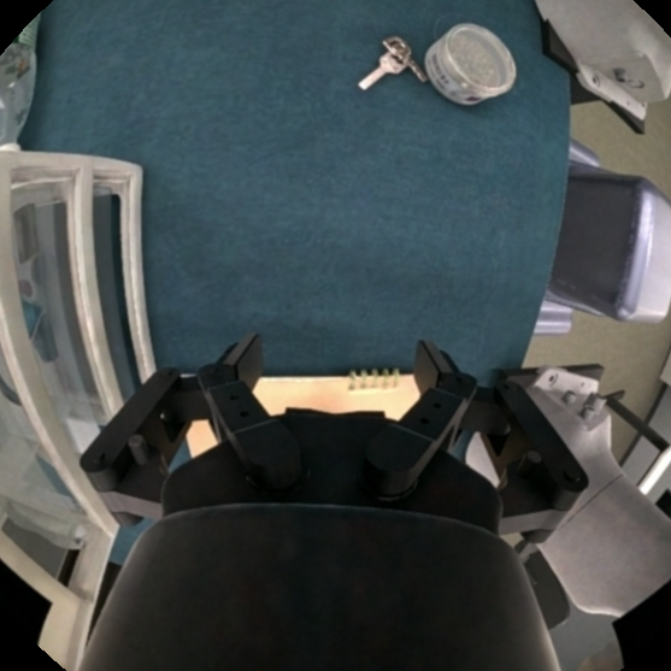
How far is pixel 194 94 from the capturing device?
146 mm

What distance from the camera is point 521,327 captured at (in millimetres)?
266

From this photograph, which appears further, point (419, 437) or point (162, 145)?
point (162, 145)

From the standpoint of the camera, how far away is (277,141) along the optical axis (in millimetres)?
172

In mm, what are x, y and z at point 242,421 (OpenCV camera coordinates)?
(-24, 22, 74)

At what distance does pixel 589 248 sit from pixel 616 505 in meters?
0.341

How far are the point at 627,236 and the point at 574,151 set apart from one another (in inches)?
19.46

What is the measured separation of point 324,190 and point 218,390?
0.519ft

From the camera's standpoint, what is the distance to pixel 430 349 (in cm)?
13.4

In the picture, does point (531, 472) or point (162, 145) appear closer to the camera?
point (531, 472)

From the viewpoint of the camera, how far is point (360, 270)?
0.219 metres

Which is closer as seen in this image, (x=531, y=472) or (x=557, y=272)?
(x=531, y=472)

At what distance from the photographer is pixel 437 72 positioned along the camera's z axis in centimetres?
14.7

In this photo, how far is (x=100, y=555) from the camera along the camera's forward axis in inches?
4.20

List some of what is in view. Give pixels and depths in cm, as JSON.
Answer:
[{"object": "silver keychain", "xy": [386, 60], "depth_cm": 15.0}, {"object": "round clear container", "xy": [451, 87], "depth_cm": 15.2}]

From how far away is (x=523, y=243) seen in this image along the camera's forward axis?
229mm

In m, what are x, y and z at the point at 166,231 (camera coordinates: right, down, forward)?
(-0.120, -0.073, 0.183)

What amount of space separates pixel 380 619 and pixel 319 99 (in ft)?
0.772
